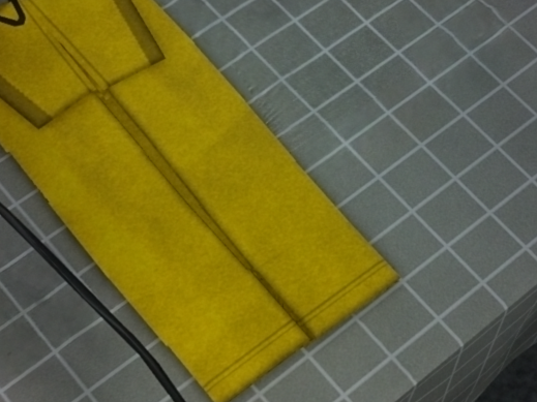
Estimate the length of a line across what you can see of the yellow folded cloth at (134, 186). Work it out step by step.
Real span: about 17.9 cm
Opposite edges: (75, 237), (241, 97)
Apparent span = sqrt((241 - 75)^2 + (237 - 97)^2) = 217 px
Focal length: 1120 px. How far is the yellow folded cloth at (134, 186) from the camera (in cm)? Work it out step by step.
Depth = focal length * real span / apparent span = 1120 * 17.9 / 217 = 92.4 cm
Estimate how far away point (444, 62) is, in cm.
94.3
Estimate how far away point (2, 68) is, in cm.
90.3
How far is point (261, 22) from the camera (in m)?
0.952
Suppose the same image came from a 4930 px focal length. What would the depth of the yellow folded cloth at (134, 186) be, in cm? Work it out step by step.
Depth = focal length * real span / apparent span = 4930 * 17.9 / 217 = 406.7 cm
